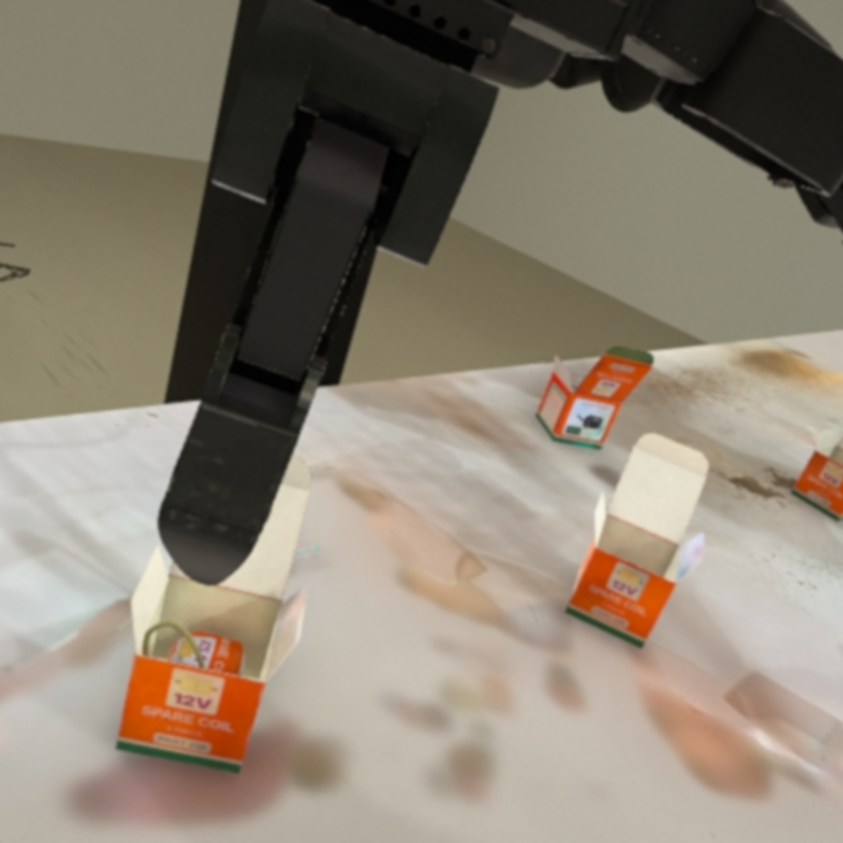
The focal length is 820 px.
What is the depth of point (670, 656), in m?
0.475
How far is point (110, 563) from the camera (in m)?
0.404
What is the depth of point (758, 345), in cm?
132.6
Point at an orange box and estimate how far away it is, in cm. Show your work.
Pixel: (646, 525)
Endpoints: (614, 635), (678, 443)
Span in the image = √((678 - 614)² + (635 - 443)²) = 202 px
True span ≈ 12.6 cm
Depth = focal length × true span / span in the image = 820 × 12.6 / 202 = 51.1 cm
